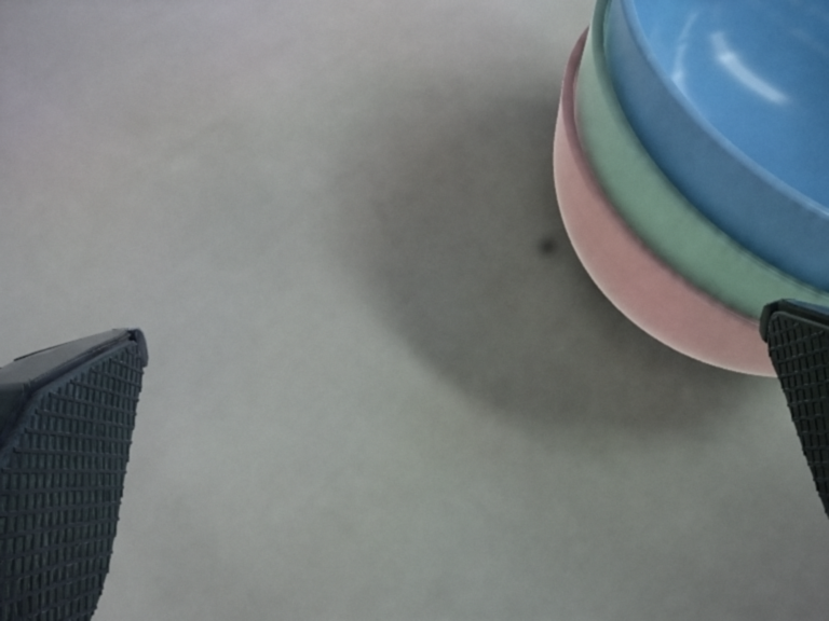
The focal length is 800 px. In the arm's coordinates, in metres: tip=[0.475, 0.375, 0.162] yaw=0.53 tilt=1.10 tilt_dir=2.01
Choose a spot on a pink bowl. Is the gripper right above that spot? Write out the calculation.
Pink bowl: at (621, 268)
Going straight down, the gripper lands at: (360, 536)
Offset right in the image ≈ 0.064 m
Offset up in the image ≈ 0.059 m
Image right, in the arm's axes = (cos(yaw), sin(yaw)) = (cos(0.53), sin(0.53)) = (0.863, 0.506)
Image up, in the arm's axes = (-sin(yaw), cos(yaw)) = (-0.506, 0.863)
Move = offset right * image right + offset up * image up = 0.064 * (0.863, 0.506) + 0.059 * (-0.506, 0.863) = (0.025, 0.083) m
Goal = tip + move = (0.475, 0.375) + (0.025, 0.083) = (0.500, 0.458) m
Length of the move = sqrt(0.025^2 + 0.083^2) = 0.087 m
Lined up (within 0.02 m)? 0.087 >= 0.02, so no
